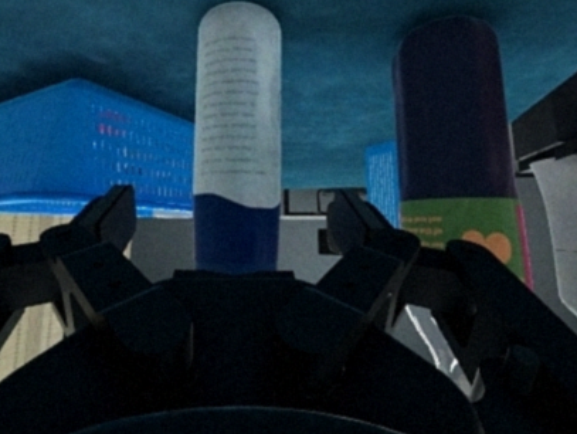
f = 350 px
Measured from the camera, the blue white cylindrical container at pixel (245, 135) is 6.7 inches away.
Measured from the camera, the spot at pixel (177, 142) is 13.8 inches away.
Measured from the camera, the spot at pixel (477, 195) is 7.3 inches away.
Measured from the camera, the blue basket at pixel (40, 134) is 9.7 inches away.
